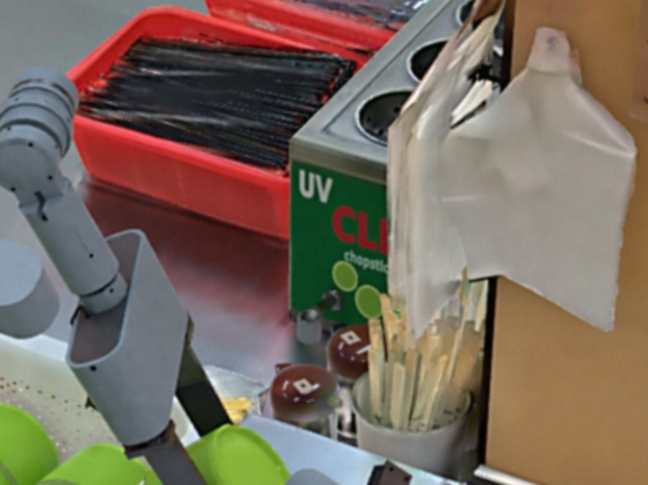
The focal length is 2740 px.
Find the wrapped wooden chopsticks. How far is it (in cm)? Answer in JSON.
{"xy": [434, 400], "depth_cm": 244.4}
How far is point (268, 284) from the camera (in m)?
2.849
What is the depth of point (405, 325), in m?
2.420
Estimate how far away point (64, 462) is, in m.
2.468
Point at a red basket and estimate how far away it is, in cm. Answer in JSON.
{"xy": [94, 143], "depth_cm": 294.9}
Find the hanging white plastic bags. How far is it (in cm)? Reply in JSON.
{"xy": [515, 180], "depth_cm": 222.0}
